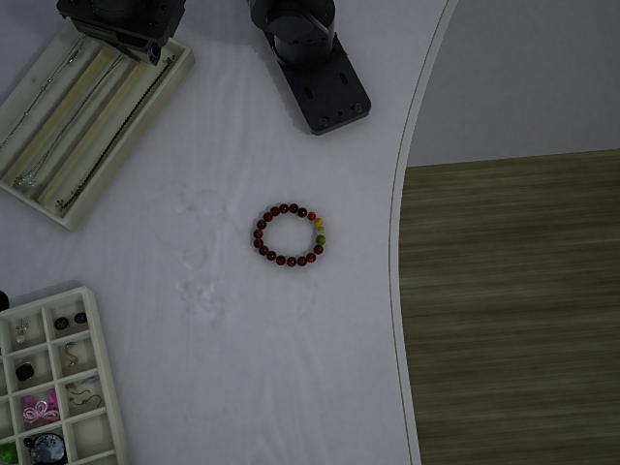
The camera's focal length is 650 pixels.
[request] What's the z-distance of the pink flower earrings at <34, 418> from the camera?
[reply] 58.9 centimeters.
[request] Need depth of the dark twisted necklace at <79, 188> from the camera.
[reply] 66.3 centimeters.
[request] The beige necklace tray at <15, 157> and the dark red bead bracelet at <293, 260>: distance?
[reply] 31.1 centimeters.
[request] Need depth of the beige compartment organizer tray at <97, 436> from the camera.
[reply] 59.7 centimeters.
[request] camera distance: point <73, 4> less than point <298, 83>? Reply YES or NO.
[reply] YES.
